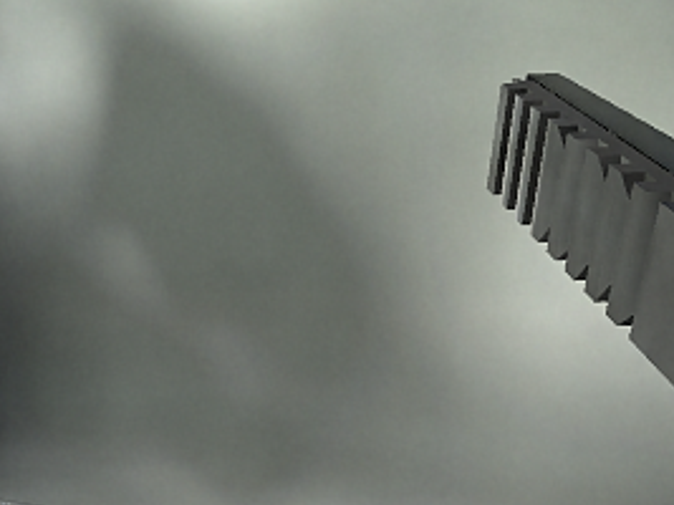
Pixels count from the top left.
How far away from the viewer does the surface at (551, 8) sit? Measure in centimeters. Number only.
14.4
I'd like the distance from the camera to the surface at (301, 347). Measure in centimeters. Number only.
20.6
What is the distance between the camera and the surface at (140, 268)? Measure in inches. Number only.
8.8
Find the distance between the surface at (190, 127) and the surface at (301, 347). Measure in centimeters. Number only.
5.4
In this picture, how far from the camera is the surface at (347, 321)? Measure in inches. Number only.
7.7
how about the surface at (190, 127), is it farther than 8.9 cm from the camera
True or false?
True.
